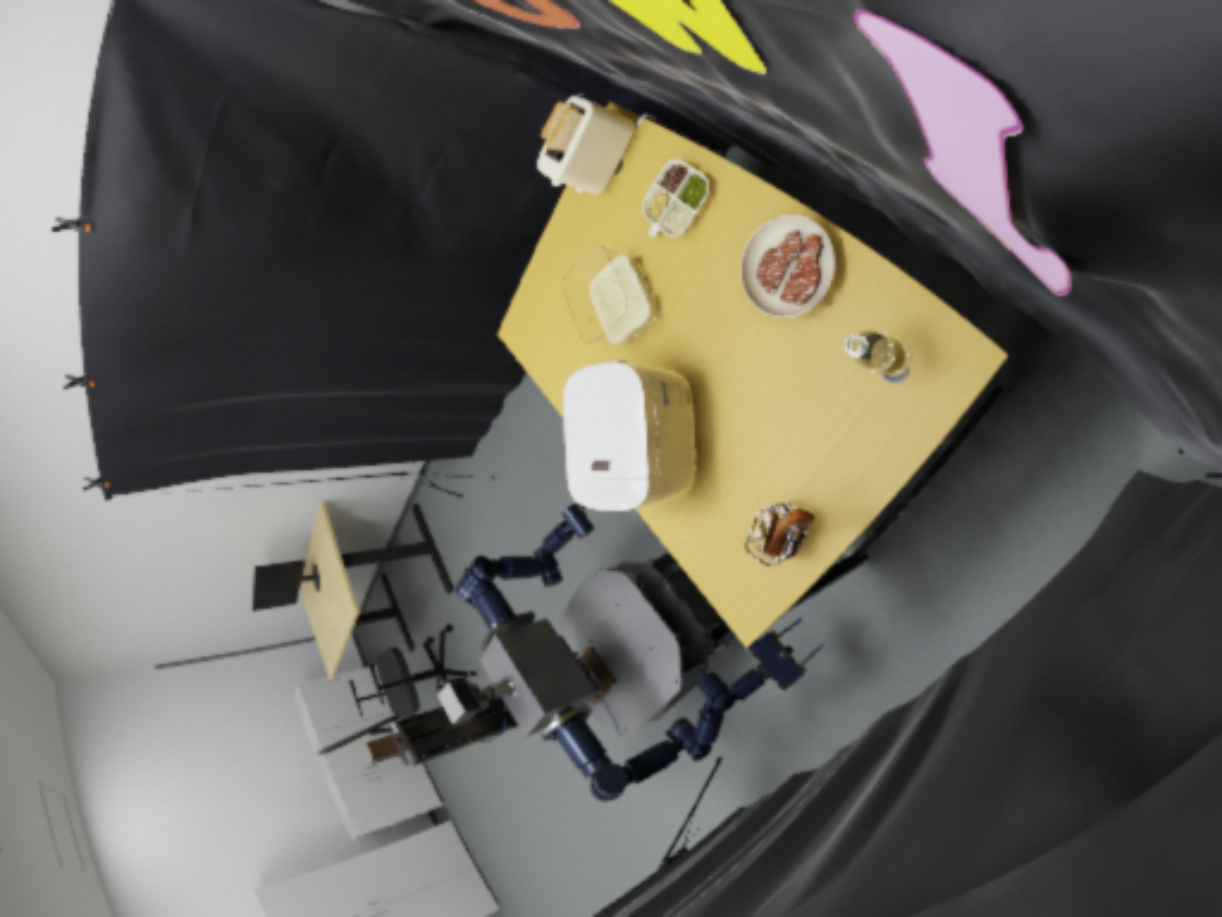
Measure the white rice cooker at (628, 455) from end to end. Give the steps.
Physical size: about 29.0 cm
Opposite edges: (628, 362), (628, 508)
Size in the image = 508 - 362 = 146 px
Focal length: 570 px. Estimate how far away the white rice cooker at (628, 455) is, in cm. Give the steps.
Distance from the camera = focal length * physical size / size in the image = 570 * 29.0 / 146 = 113.2 cm
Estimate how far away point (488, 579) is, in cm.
181.2
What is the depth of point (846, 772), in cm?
129.0
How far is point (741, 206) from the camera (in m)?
1.115
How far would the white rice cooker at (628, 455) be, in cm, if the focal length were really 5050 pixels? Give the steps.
Distance from the camera = focal length * physical size / size in the image = 5050 * 29.0 / 146 = 1003.1 cm
